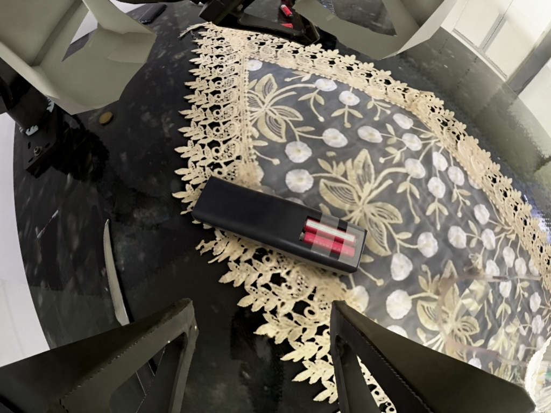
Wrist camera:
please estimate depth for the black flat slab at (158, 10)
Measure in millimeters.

Depth: 382 mm.

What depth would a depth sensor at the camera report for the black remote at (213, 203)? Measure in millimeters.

The camera is 218 mm from the black remote at (213, 203).

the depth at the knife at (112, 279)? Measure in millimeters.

Its depth is about 203 mm.

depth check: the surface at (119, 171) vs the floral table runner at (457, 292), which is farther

Looks like the surface at (119, 171).

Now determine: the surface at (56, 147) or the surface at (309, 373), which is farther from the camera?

The farther one is the surface at (56, 147).

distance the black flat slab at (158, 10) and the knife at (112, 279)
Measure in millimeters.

Just about 511 mm.

